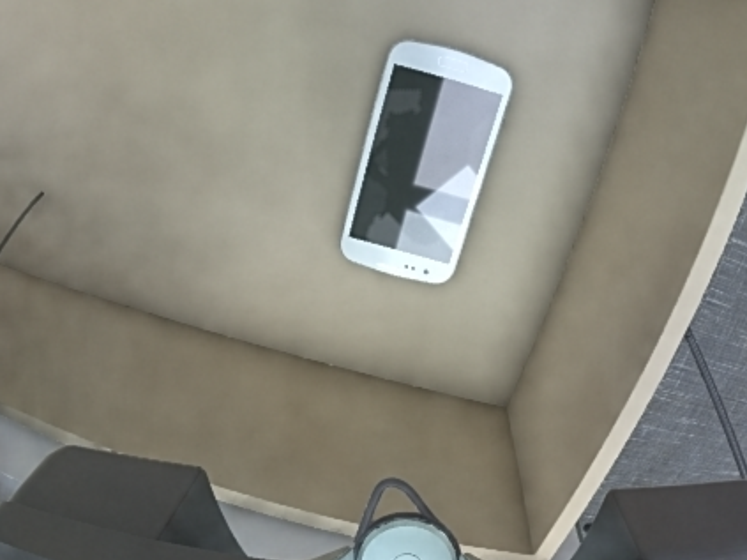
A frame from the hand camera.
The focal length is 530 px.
Does the white smartphone seen at x=399, y=174 measure less than 0.1 meters from side to side? Answer yes or no.
Answer:
Yes.
length the white smartphone seen at x=399, y=174 please
Answer in meters.
Answer:
0.13
The white smartphone seen at x=399, y=174 is how far from the camera? Answer in meters.
Answer:
0.28
